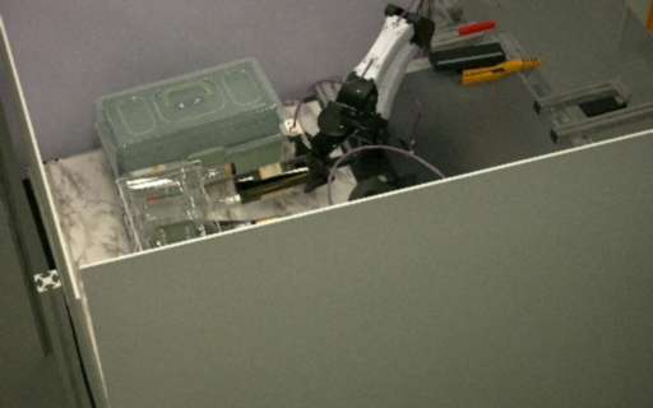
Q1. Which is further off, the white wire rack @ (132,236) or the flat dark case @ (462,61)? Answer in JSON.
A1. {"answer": "flat dark case"}

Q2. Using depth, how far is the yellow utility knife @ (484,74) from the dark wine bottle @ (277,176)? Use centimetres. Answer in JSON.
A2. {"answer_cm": 71}

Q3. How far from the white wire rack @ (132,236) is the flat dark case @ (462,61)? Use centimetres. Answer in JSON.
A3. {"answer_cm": 102}

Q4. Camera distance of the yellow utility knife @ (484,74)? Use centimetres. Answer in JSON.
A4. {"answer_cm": 331}

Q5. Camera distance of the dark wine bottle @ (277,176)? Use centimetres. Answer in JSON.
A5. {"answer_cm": 293}

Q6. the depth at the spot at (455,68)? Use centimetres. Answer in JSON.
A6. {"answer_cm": 331}

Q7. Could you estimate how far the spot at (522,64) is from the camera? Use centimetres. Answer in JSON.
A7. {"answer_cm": 335}

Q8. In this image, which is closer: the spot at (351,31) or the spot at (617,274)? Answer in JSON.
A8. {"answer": "spot at (617,274)"}

